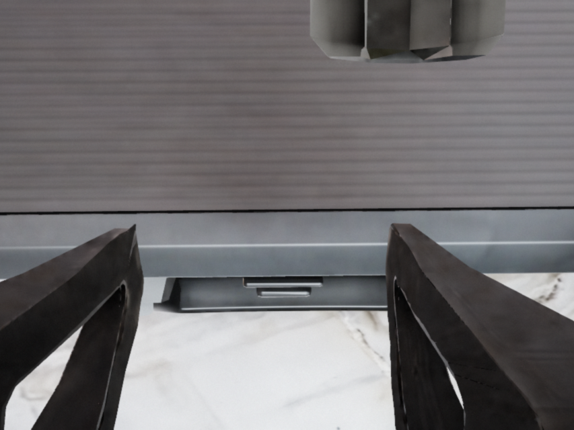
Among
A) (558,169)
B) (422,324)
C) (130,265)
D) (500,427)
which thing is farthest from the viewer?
(558,169)

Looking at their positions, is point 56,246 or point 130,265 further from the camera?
point 56,246

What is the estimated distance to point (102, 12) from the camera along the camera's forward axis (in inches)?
8.56

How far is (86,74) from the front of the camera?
0.216m

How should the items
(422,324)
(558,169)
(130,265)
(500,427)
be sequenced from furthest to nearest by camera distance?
(558,169) → (130,265) → (422,324) → (500,427)

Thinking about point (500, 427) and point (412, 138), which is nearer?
point (500, 427)

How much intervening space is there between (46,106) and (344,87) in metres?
0.105

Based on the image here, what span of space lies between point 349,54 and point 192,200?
197 millimetres

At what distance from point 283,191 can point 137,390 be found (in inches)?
6.21

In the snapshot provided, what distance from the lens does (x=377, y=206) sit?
0.211 m

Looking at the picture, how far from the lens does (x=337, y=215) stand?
211mm

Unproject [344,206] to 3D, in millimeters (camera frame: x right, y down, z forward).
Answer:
(20, -3, 211)

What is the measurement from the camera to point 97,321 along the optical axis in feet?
0.392

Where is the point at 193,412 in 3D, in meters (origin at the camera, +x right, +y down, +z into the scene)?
(-0.048, 0.101, 0.309)

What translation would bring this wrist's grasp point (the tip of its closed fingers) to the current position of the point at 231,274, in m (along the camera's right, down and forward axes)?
(-0.015, 0.013, 0.089)

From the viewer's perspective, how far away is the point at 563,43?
21.3cm

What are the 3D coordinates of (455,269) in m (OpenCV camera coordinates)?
(0.027, 0.009, 0.095)

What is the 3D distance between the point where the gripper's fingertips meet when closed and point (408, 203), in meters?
0.094

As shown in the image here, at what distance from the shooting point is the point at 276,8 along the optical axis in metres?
0.216

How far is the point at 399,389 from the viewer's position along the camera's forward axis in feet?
0.363

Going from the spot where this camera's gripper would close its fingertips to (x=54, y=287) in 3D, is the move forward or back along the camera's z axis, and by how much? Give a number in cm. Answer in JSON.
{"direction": "back", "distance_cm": 4.0}

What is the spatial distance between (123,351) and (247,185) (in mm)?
100

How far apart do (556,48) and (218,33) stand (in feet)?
0.396

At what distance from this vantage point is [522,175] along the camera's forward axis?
0.691 feet

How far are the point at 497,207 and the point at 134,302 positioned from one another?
0.135 metres

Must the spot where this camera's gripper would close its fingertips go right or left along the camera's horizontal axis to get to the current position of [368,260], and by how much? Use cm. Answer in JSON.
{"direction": "right", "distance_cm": 3.4}

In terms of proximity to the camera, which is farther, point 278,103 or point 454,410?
point 278,103
